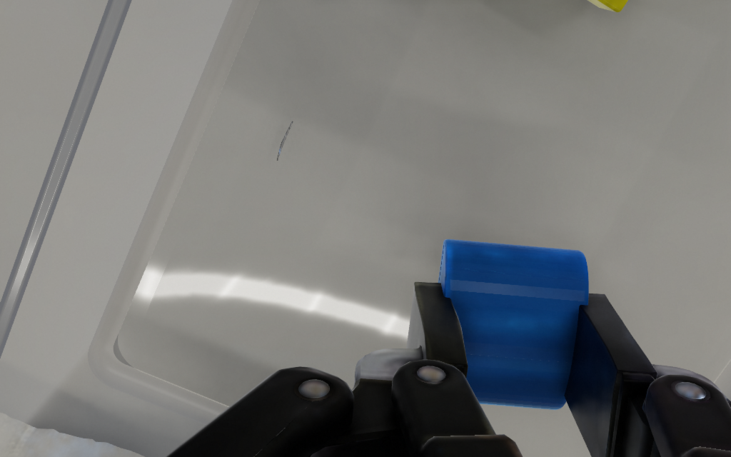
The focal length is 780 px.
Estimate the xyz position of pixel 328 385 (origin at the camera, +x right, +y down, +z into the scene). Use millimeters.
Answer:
(-5, 23, 117)

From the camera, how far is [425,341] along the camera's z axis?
0.137m

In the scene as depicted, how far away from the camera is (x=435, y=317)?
147 mm

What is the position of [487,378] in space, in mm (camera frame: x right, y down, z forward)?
(25, 31, 163)

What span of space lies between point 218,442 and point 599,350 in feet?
0.246

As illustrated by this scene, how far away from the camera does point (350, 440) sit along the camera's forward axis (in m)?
0.114

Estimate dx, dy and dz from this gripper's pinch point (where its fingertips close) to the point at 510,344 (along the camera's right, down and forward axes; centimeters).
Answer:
(0.0, 0.3, -1.0)

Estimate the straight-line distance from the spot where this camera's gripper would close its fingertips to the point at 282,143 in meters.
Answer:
0.067

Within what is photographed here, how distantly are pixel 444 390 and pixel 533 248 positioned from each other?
2.21 inches

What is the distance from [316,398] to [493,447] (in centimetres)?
2.8

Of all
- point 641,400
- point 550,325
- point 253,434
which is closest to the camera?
point 253,434

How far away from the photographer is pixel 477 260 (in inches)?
6.27

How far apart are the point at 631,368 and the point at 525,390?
35mm

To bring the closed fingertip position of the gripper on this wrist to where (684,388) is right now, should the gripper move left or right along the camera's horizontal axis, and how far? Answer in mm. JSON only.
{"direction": "right", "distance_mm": 20}

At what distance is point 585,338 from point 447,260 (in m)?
0.031

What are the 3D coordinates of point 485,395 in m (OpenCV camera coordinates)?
(0.026, 0.036, 0.166)

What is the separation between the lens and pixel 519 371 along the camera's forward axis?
0.529ft

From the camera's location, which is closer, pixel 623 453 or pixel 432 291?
pixel 623 453

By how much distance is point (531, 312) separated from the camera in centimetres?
15.8

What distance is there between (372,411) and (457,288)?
43mm

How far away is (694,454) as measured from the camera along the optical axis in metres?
0.100

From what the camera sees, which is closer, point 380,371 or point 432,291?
point 380,371

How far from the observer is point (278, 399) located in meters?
0.112

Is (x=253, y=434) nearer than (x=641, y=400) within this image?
Yes

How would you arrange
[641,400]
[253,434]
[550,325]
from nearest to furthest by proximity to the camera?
[253,434]
[641,400]
[550,325]

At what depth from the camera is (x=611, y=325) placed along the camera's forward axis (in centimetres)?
14.9
